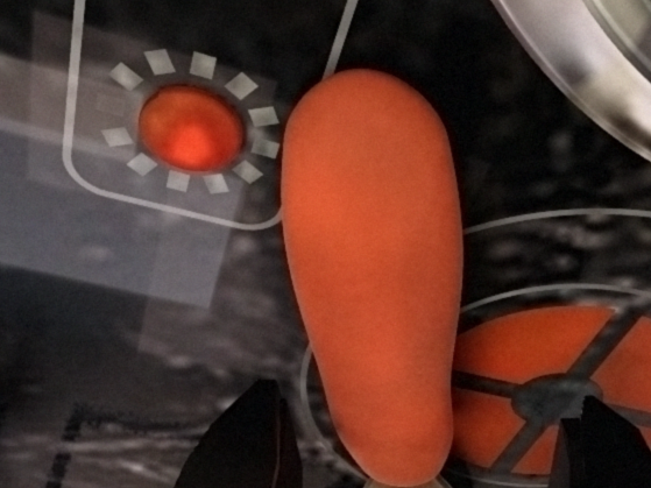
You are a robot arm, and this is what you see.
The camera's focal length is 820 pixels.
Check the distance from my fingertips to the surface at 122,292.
roughly 5.0 cm

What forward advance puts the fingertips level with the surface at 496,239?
That'd be 1.5 cm.

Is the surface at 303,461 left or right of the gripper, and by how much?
I'd say 2.4 cm left.

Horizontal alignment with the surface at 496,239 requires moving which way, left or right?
Right, judging by the image.

